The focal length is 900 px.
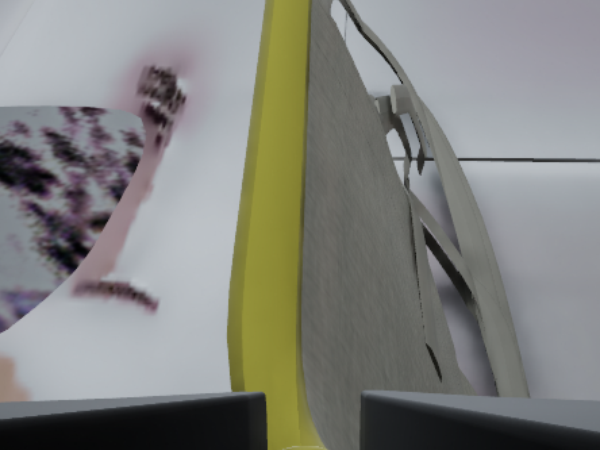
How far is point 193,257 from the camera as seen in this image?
0.455m

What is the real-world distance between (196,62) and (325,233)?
0.463 meters

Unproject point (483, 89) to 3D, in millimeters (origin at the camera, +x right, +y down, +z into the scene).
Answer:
(119, -88, 581)

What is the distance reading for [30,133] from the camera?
0.528m

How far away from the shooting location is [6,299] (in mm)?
427

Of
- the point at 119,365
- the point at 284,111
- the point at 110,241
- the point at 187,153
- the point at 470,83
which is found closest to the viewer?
the point at 284,111

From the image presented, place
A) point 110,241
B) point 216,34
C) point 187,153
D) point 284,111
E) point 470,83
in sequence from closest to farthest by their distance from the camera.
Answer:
point 284,111 → point 110,241 → point 187,153 → point 470,83 → point 216,34

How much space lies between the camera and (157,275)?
445mm

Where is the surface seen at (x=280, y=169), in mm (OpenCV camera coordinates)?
(-3, -9, 150)

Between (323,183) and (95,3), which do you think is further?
(95,3)

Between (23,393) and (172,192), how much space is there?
149mm

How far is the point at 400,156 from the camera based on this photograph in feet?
1.728

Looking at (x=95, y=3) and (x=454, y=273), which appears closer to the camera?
(x=454, y=273)

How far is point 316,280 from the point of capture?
0.148 meters

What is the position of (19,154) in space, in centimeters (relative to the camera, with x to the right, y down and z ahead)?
(-15.7, -3.9, 51.1)

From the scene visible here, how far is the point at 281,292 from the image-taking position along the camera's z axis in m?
0.128

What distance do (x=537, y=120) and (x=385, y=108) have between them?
0.222 meters

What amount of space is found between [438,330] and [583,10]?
47.8cm

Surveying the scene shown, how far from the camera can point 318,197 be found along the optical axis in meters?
0.166

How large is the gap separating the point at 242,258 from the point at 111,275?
0.323 meters

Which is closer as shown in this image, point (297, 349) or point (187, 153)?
point (297, 349)

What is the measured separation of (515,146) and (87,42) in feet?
0.976

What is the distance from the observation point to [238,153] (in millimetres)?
526
